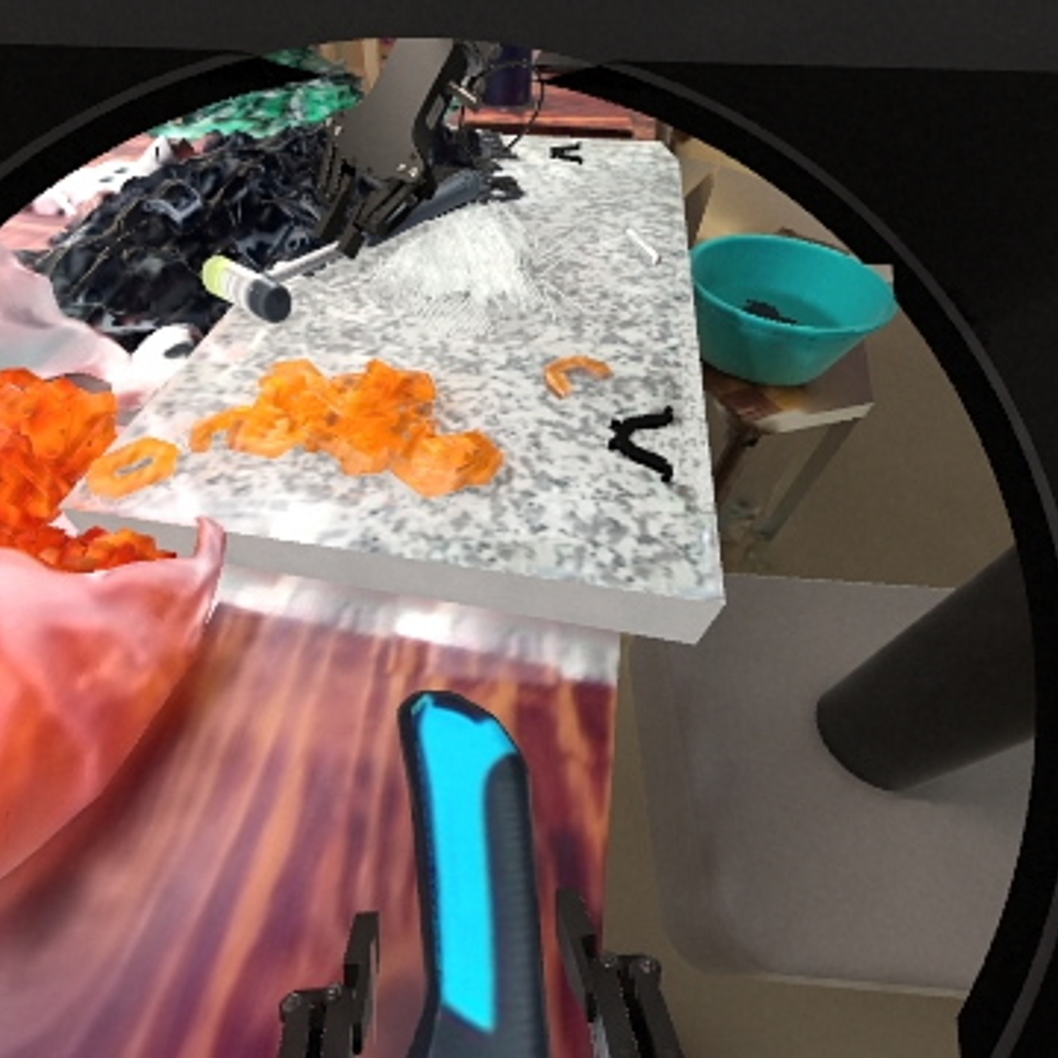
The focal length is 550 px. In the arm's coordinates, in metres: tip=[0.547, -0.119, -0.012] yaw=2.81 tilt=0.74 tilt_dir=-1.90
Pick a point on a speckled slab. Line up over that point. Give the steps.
Speckled slab: at (656, 536)
Going straight down, the gripper lands at: (467, 928)
Offset right in the picture ≈ 0.091 m
Offset up in the picture ≈ 0.135 m
Picture right, in the arm's axes = (cos(yaw), sin(yaw)) = (cos(2.81), sin(2.81)) = (-0.946, 0.326)
Picture up, in the arm's axes = (-sin(yaw), cos(yaw)) = (-0.326, -0.946)
Move = offset right × picture right + offset up × picture up = 0.091 × (-0.946, 0.326) + 0.135 × (-0.326, -0.946) = (-0.130, -0.098) m
Goal = tip + move = (0.547, -0.119) + (-0.130, -0.098) = (0.417, -0.217) m
Distance to move = √((-0.130)² + (-0.098)²) = 0.163 m
Already lined up (within 0.02 m)? 0.163 ≥ 0.02, so no
